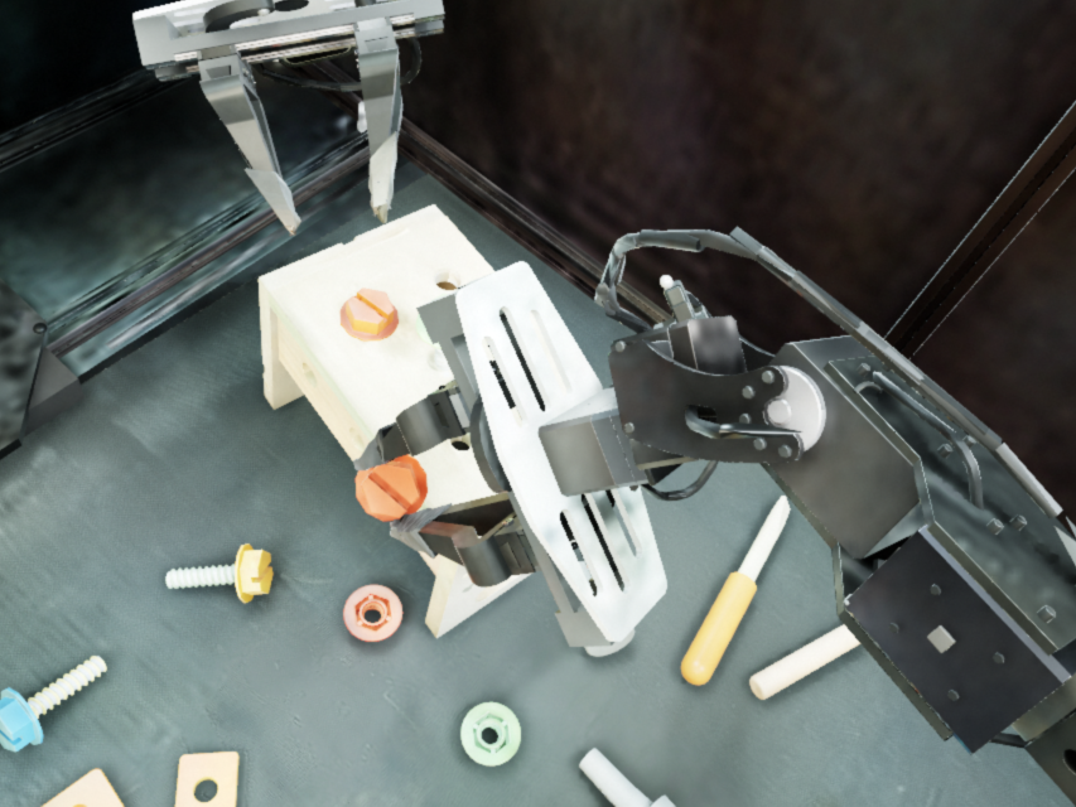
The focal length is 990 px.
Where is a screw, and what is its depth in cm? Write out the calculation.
Pixel: (356, 319)
Edges: (353, 296), (386, 337)
Size in pixels = sqrt((386 - 353)^2 + (337 - 296)^2) = 53 px
Real size ≈ 3.0 cm
Depth = focal length * real size / size in pixels = 990 * 3.0 / 53 = 56.0 cm
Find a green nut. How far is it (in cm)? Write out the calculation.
Pixel: (490, 757)
Edges: (460, 733), (520, 733)
Size in pixels = 520 - 460 = 60 px
Real size ≈ 3.4 cm
Depth = focal length * real size / size in pixels = 990 * 3.4 / 60 = 56.1 cm
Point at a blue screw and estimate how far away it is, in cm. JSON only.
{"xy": [6, 718], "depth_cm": 50.3}
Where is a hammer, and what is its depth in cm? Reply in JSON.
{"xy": [770, 677], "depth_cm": 61.5}
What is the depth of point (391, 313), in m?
0.569
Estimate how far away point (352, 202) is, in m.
0.800
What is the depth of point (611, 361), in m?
0.334
